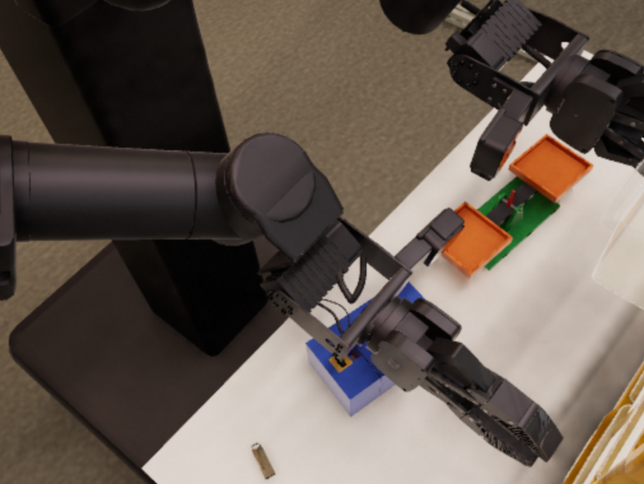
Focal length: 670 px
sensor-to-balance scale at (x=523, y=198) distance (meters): 0.785
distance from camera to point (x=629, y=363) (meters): 0.704
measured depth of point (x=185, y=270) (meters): 0.914
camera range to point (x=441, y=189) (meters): 0.844
